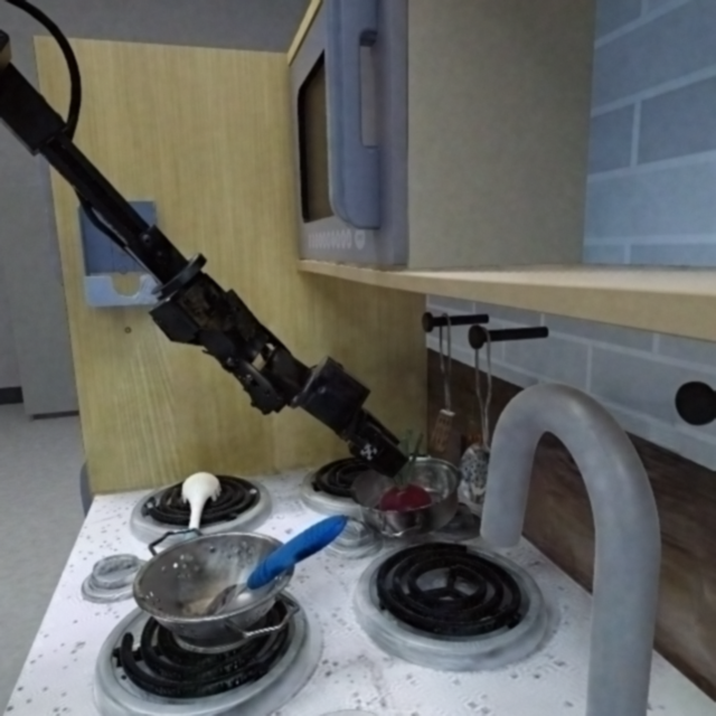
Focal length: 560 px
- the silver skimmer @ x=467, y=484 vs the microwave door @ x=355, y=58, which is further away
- The silver skimmer.
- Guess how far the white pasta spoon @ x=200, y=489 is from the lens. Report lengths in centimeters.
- Roughly 52.2 centimeters.
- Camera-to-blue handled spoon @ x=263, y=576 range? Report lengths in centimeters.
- Roughly 34.2 centimeters.
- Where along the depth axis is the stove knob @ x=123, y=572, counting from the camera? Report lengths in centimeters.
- Roughly 42.9 centimeters.
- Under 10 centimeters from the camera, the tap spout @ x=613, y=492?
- No.
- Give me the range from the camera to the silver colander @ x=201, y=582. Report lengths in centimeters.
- Roughly 37.9 centimeters.
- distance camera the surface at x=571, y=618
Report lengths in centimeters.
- Roughly 38.3 centimeters.
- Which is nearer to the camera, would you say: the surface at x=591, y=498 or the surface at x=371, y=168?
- The surface at x=591, y=498.
